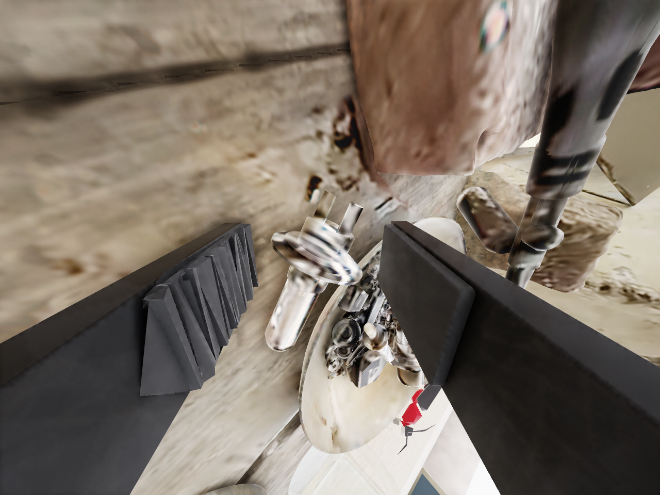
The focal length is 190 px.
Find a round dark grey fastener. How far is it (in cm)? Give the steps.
Location: (348, 336)
Edge pixels: (335, 322), (356, 343)
Apparent size = √((356 − 335)² + (343 − 322)²) = 30 px
Real size ≈ 2.0 cm
Depth = focal length × real size ÷ apparent size = 190 × 2.0 ÷ 30 = 12.7 cm
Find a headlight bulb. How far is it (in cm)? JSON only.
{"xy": [310, 267], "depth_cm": 6.7}
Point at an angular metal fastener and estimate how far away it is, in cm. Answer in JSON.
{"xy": [364, 367], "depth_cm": 14.3}
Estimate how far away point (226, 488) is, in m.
0.115
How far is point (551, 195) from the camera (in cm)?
10.1
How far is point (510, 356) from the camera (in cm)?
2.9
